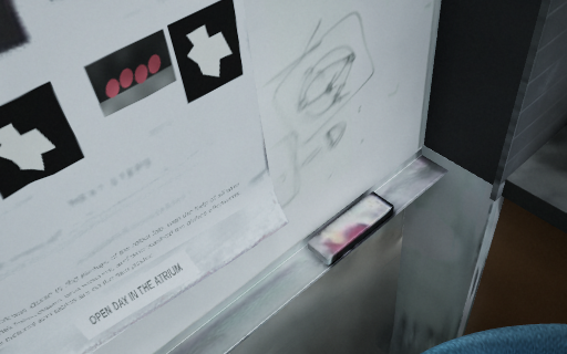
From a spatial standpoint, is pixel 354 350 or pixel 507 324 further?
pixel 354 350

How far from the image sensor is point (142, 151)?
1.596 feet

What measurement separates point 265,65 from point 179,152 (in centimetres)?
13.3

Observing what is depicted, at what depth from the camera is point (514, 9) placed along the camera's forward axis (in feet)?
2.127

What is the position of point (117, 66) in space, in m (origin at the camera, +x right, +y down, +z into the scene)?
(-0.133, -0.088, 0.427)

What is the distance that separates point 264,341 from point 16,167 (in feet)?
2.069

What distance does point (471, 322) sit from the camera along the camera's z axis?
116.4cm

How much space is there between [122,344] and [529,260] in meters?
0.677

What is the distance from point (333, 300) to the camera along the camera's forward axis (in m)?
1.056

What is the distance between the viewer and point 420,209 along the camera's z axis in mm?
1029

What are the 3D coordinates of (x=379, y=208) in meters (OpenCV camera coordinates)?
(0.149, 0.049, 0.830)

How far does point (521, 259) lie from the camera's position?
36.60 inches

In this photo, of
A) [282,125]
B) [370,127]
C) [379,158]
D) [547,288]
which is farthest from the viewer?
[547,288]

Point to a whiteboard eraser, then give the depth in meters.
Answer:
(332, 241), 0.794 meters

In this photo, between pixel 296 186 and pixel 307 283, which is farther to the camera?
pixel 307 283

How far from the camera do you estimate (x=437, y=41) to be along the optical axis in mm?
769

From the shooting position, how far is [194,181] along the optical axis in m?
0.551

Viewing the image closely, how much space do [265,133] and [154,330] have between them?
0.287m
